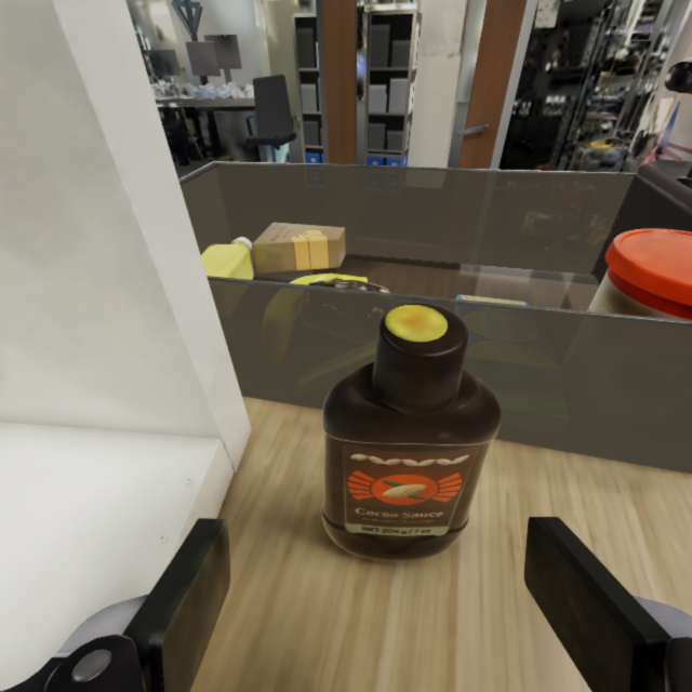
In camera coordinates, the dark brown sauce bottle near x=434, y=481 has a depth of 15 cm.
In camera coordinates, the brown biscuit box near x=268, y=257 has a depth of 45 cm.
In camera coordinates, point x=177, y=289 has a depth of 17 cm.
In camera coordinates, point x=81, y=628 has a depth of 7 cm.
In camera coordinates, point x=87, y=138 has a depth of 12 cm.
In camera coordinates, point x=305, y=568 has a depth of 21 cm.
